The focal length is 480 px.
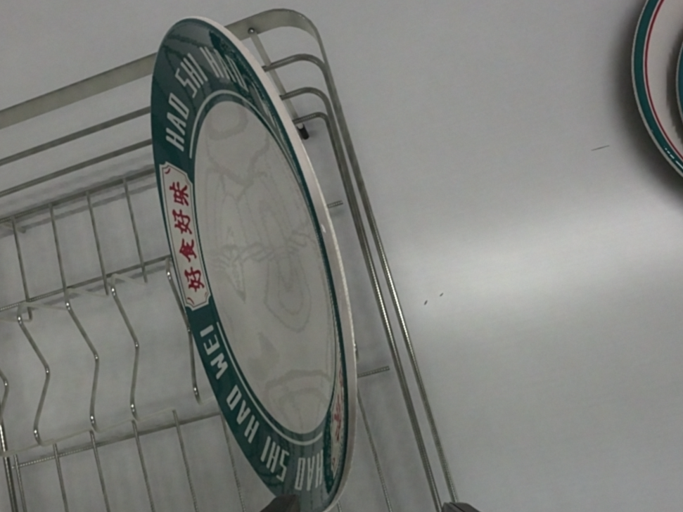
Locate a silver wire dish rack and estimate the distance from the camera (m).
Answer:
[5, 456], 0.261 m

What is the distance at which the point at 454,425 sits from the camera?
0.310 meters

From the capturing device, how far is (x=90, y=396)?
352mm

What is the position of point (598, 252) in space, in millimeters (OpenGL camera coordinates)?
(166, 2, -306)

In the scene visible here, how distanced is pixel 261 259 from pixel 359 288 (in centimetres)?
15.1

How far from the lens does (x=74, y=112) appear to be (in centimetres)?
37.8

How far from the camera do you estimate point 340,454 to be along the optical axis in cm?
12.7

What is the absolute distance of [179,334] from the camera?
34.6 centimetres

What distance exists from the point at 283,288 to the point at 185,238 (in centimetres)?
10.1

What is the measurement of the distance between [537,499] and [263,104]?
293mm

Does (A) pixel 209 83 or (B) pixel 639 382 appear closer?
(A) pixel 209 83

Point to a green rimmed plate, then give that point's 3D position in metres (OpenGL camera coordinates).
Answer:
[247, 205], at (-0.037, 0.020, -0.185)

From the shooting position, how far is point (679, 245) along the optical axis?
0.982ft

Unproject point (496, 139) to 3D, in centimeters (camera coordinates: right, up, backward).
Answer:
(10.5, 7.9, -32.4)

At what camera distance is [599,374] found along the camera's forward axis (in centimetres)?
29.9

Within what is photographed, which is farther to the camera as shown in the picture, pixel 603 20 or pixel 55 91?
pixel 603 20

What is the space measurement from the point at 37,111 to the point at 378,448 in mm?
285

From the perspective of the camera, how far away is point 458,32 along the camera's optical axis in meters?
0.336

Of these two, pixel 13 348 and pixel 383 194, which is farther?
pixel 13 348
